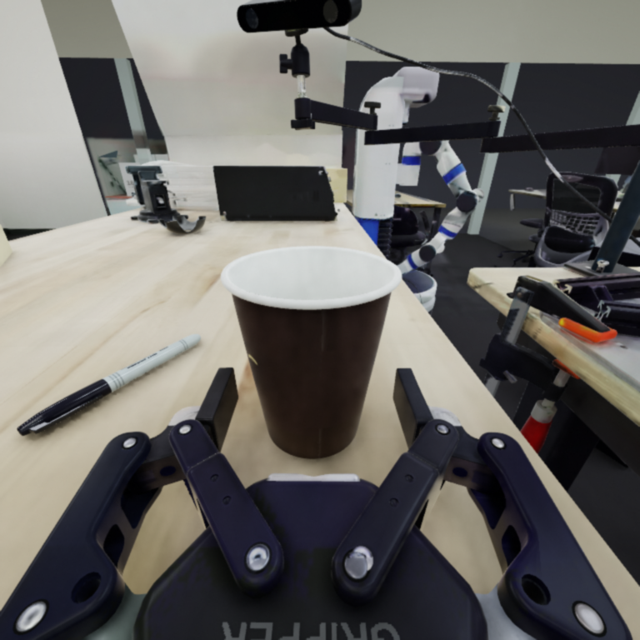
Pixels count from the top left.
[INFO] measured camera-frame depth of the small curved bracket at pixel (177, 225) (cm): 69
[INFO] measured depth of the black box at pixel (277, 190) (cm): 85
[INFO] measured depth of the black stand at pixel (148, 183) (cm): 82
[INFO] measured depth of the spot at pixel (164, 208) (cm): 87
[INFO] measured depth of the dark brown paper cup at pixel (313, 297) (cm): 20
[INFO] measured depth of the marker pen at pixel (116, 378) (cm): 22
